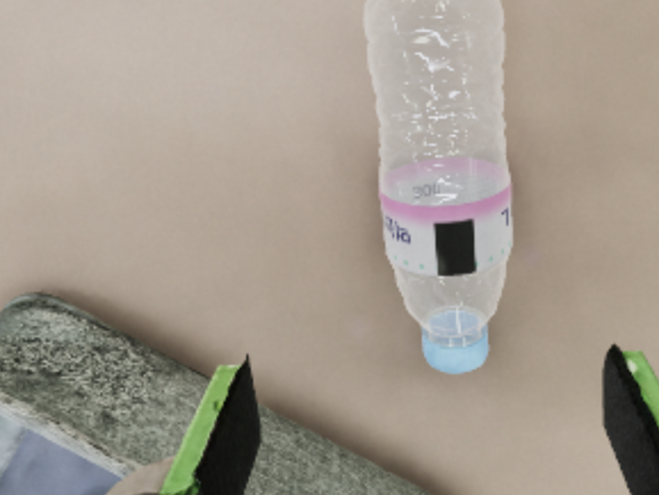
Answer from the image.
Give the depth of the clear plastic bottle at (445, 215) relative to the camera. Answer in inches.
8.7 inches or so.
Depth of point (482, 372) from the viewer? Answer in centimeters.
I'd say 32.0 centimeters.
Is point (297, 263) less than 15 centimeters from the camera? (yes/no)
no
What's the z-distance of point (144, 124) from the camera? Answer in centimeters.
That's 28.1 centimeters.
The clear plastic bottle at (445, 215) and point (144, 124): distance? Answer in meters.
About 0.148 meters, straight-line.
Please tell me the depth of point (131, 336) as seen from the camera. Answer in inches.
Its depth is about 13.2 inches.
